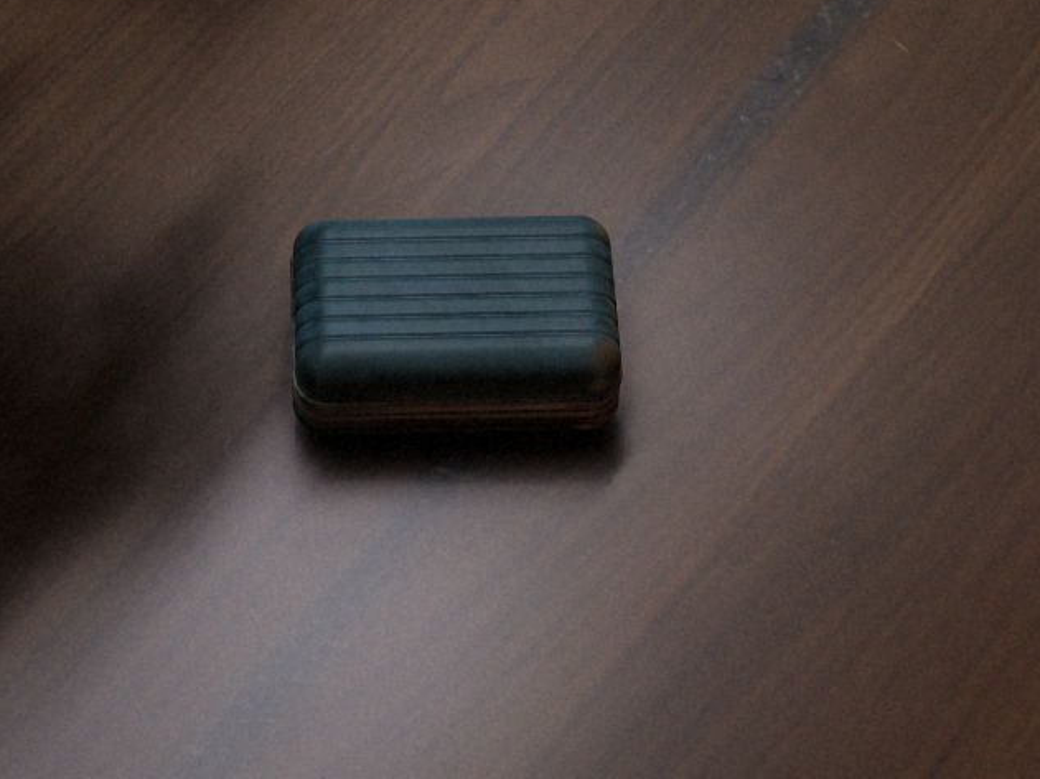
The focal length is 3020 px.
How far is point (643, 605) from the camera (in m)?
1.084
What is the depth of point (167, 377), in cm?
113.0
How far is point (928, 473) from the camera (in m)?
1.122
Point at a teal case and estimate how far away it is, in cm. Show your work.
Pixel: (528, 326)
Edges: (291, 328), (617, 321)
Apparent size = √((617 − 291)² + (328 − 321)²) = 326 px
True size ≈ 11.8 cm
Depth = focal length × true size / apparent size = 3020 × 11.8 / 326 = 109.3 cm
